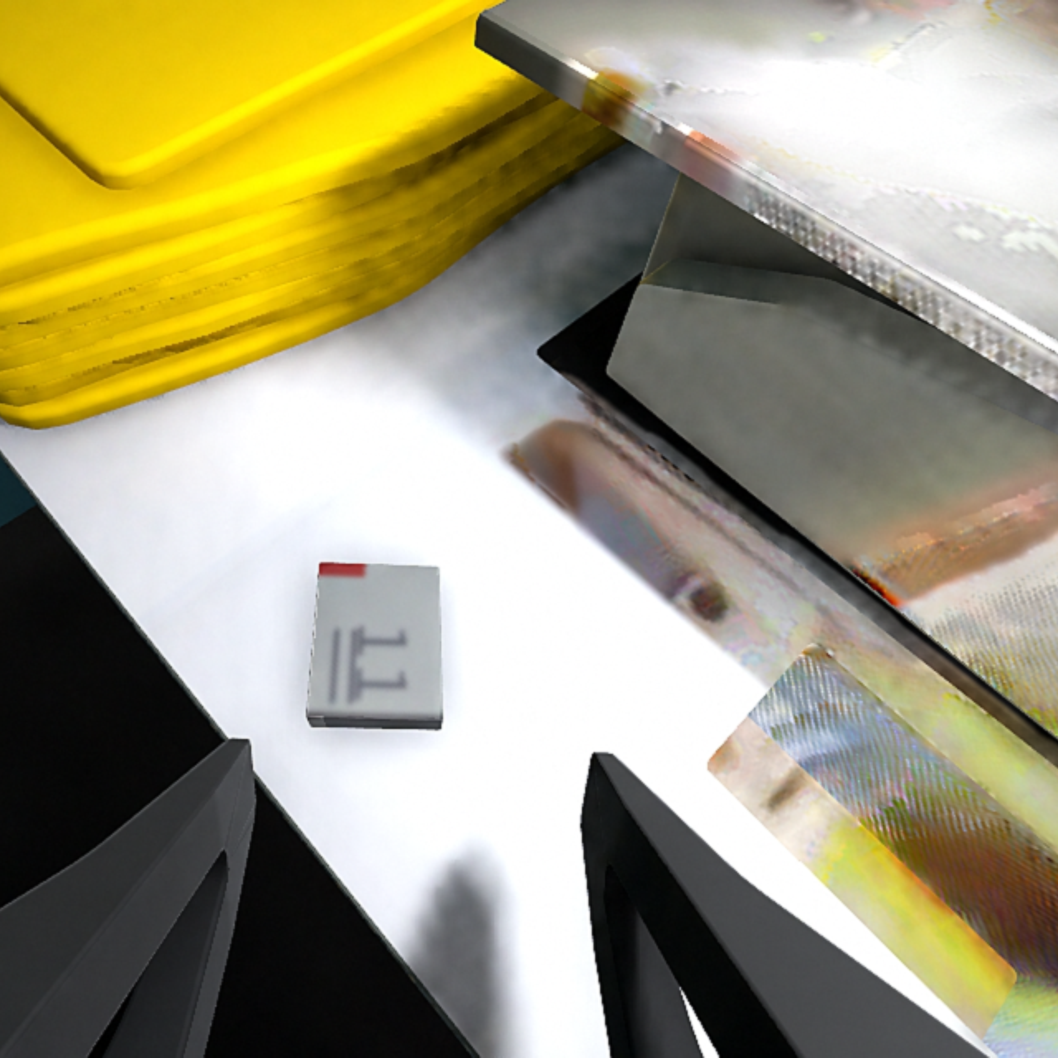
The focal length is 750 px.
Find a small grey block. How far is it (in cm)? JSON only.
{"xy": [356, 647], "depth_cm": 14.8}
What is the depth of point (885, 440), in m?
0.14
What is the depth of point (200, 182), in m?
0.16
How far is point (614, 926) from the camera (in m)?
0.09
